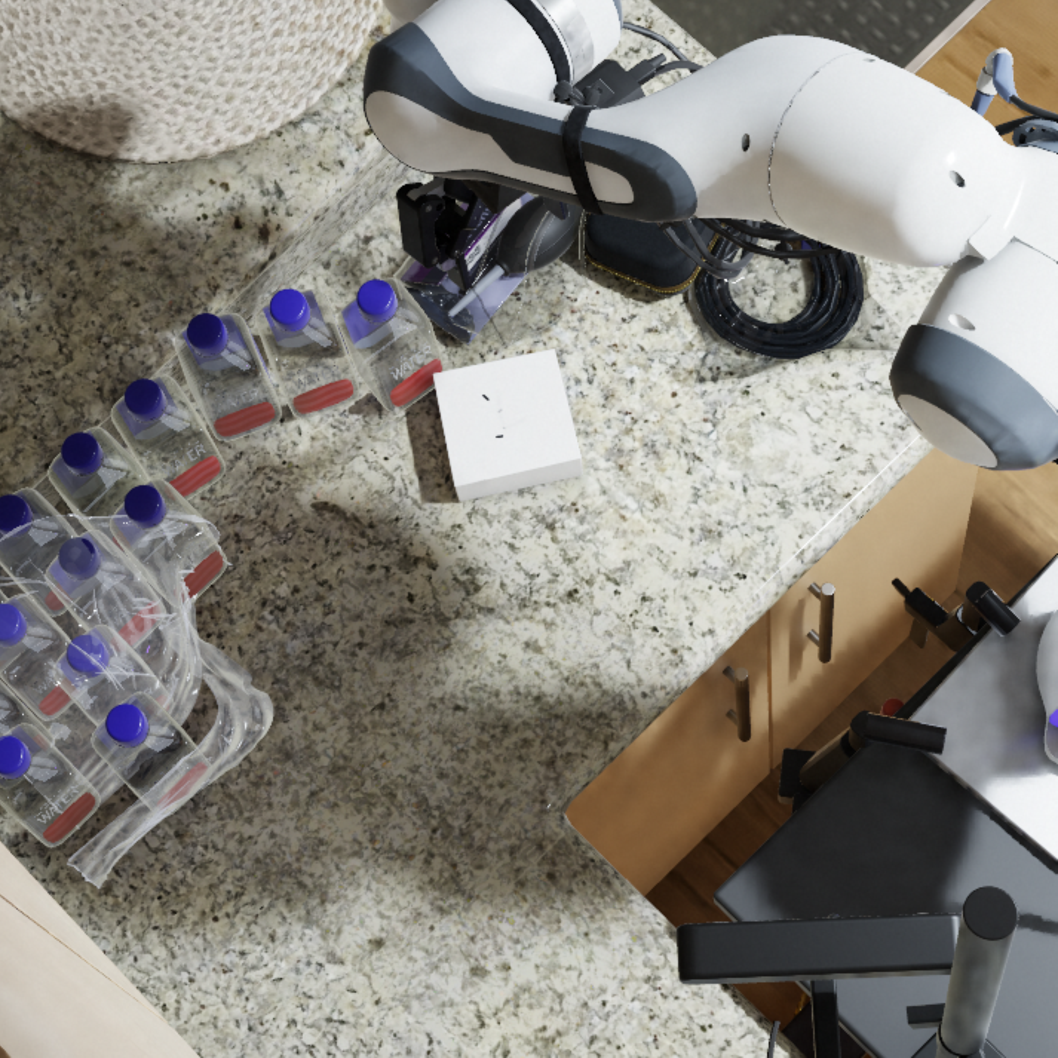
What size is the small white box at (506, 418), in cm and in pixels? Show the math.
Actual size ≈ 10.6 cm
Endpoints: (495, 360), (521, 488)
Apparent size = √((521 − 495)² + (488 − 360)²) = 131 px
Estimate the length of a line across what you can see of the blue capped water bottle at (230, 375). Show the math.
Actual size ≈ 6.3 cm
Endpoints: (191, 392), (263, 362)
Apparent size = √((263 − 191)² + (392 − 362)²) = 78 px
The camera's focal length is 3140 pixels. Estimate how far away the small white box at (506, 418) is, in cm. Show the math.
Distance = focal length × actual size / apparent size = 3140 × 10.6 / 131 = 254.1 cm
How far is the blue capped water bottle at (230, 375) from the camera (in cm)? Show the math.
Distance = focal length × actual size / apparent size = 3140 × 6.3 / 78 = 253.6 cm
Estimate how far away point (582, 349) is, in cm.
261.4
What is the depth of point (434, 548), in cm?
258.1
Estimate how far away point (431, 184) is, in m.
2.17
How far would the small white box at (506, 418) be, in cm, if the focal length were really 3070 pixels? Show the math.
Distance = focal length × actual size / apparent size = 3070 × 10.6 / 131 = 248.4 cm
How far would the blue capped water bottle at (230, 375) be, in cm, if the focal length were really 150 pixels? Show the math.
Distance = focal length × actual size / apparent size = 150 × 6.3 / 78 = 12.1 cm
